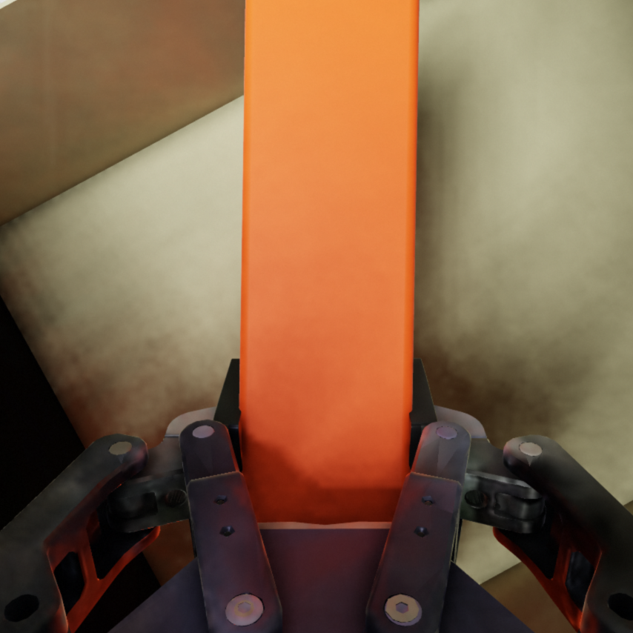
Judging from the image, how far is pixel x=224, y=466 from pixel x=230, y=330? (Unit: mm) Approximately 241 millimeters.
What's the camera's distance to pixel x=154, y=146? (Unit: mm) About 377 millimeters from the camera.
Q: distance between pixel x=259, y=135 and pixel x=298, y=354? (Unit: mm) Around 58 millimeters.
Which of these two is further from the camera: pixel x=259, y=135, pixel x=628, y=232? Pixel x=628, y=232 is further.
